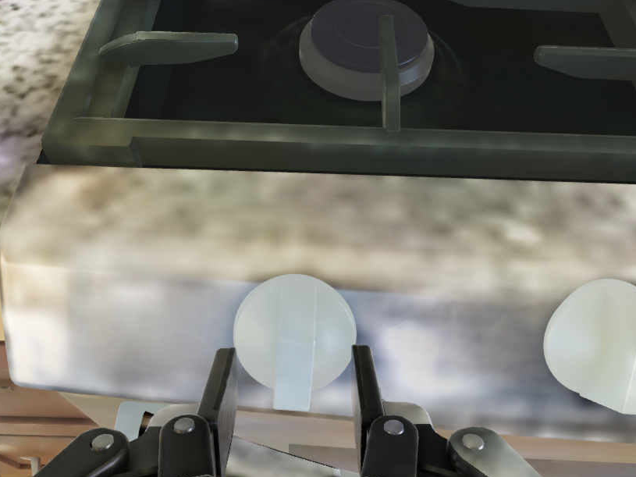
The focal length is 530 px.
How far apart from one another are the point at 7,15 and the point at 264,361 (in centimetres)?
26.3

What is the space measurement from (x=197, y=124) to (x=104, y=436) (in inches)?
5.78

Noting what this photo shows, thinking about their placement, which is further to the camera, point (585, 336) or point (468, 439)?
point (585, 336)

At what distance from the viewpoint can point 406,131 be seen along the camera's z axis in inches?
9.49

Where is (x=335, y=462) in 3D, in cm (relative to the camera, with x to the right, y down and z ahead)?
(1.2, 14.9, 36.4)

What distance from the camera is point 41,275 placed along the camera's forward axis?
0.704 ft

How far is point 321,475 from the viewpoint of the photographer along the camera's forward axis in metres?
0.249

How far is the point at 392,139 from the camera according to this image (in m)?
0.238

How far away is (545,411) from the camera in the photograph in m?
0.227

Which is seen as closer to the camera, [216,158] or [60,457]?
[60,457]

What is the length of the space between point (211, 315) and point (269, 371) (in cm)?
3.2

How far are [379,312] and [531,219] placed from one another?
77 millimetres

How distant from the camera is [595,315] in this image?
0.210 meters

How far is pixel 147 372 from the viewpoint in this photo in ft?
0.743

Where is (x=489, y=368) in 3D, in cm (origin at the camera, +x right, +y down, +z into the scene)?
(7.0, 5.3, 22.1)

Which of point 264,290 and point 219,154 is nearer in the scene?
point 264,290

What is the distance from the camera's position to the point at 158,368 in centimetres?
22.6

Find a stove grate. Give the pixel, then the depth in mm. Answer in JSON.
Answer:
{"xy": [136, 1], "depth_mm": 289}

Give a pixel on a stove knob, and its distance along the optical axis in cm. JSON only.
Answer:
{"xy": [311, 323], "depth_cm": 19.2}
